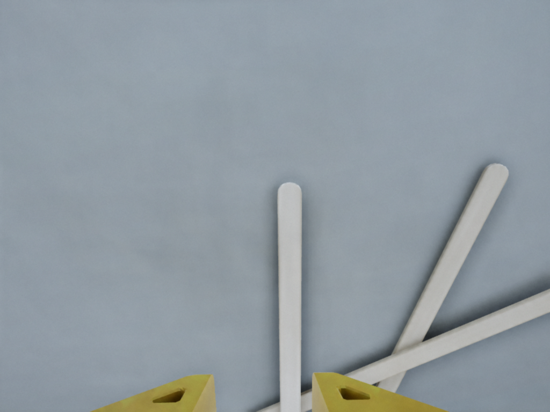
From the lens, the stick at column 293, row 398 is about 12.3 cm away.
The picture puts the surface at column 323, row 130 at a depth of 10.1 cm.
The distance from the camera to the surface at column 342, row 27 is 9.3 cm.
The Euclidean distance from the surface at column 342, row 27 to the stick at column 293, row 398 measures 10.7 cm.
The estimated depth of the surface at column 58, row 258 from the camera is 11.3 cm.
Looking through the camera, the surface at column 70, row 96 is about 9.9 cm away.
